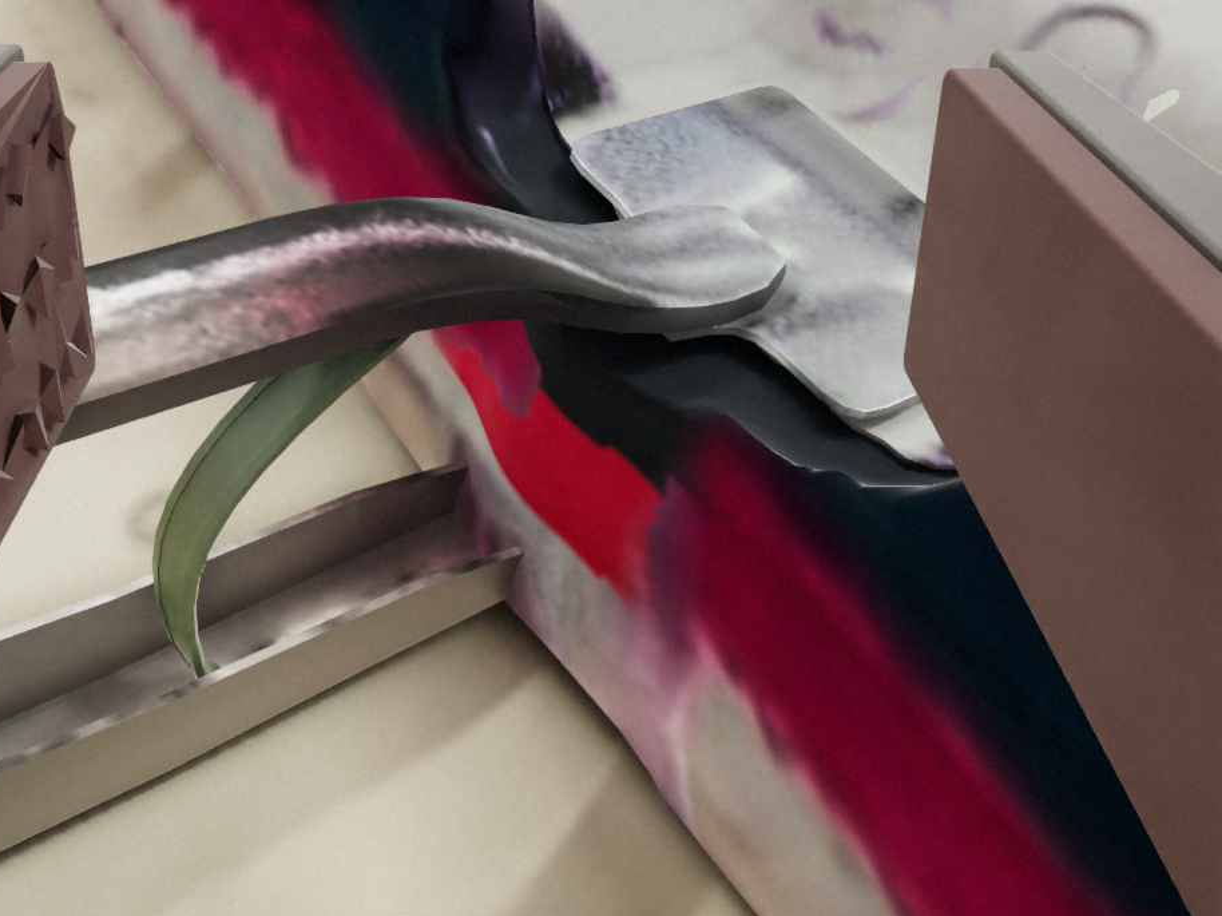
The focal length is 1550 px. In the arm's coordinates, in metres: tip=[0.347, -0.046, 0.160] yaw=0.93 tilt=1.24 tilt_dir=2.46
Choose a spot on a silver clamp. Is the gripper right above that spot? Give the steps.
Silver clamp: at (123, 674)
Spot straight below the gripper: (405, 899)
Offset right in the image ≈ -0.032 m
Offset up in the image ≈ 0.024 m
Image right, in the arm's axes = (cos(yaw), sin(yaw)) = (cos(0.93), sin(0.93)) = (0.598, 0.802)
Image up, in the arm's axes = (-sin(yaw), cos(yaw)) = (-0.802, 0.598)
Move = offset right × image right + offset up × image up = -0.032 × (0.598, 0.802) + 0.024 × (-0.802, 0.598) = (-0.038, -0.011) m
Target = tip + move = (0.347, -0.046) + (-0.038, -0.011) = (0.309, -0.057) m
Length of the move = √((-0.038)² + (-0.011)²) = 0.040 m
Lined up (within 0.02 m)? 0.040 ≥ 0.02, so no
